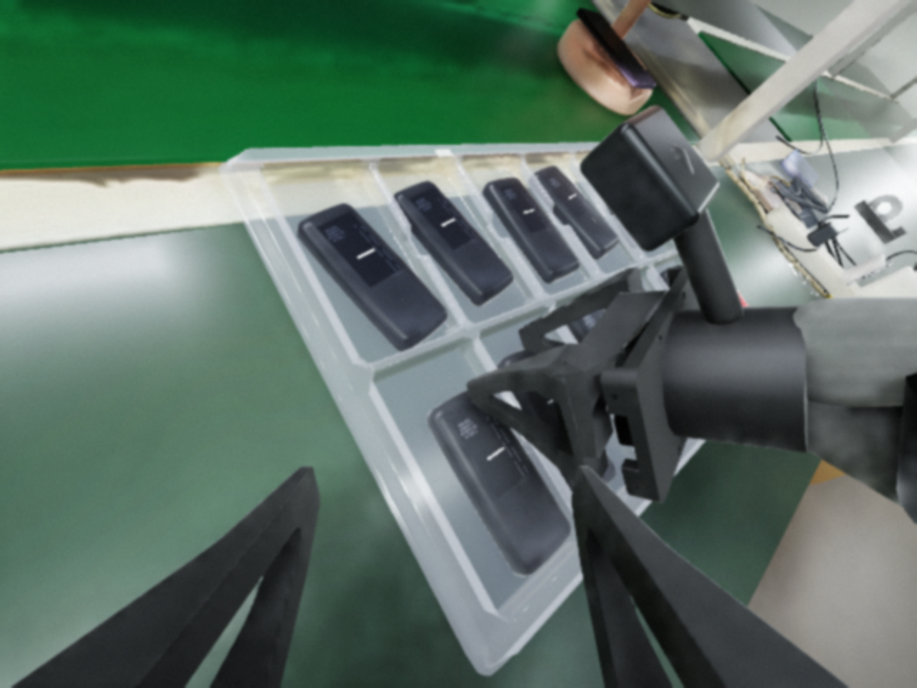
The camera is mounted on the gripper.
Right now, the phone at (499, 499) is 14.6 cm from the gripper tips.
Right now, point (426, 103) is 42.2 cm from the gripper tips.
Right now, point (876, 483) is 14.8 cm from the gripper tips.
Right now, point (517, 383) is 8.8 cm from the gripper tips.
